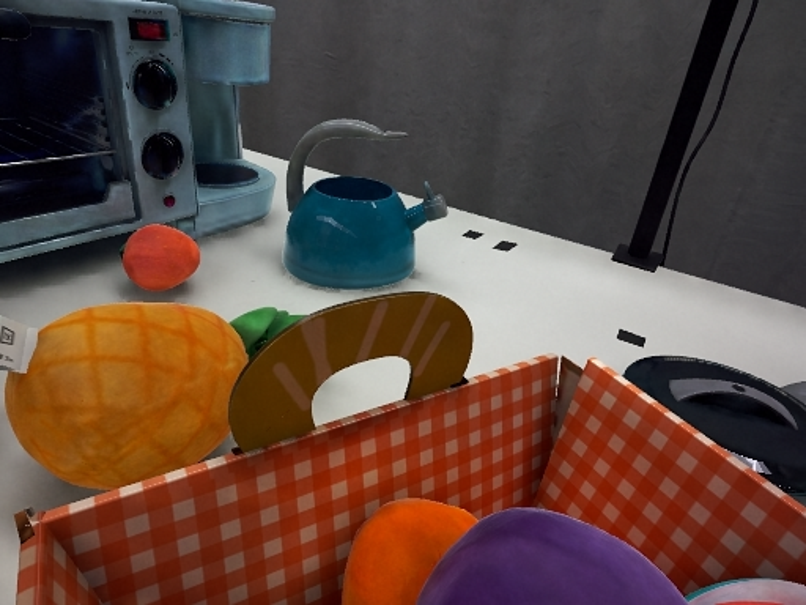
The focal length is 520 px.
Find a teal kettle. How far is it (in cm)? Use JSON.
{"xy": [359, 230], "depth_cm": 42.9}
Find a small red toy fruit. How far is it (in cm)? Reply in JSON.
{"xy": [161, 246], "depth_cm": 38.9}
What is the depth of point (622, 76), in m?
0.884
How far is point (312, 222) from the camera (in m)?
0.434
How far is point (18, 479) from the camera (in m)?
0.245
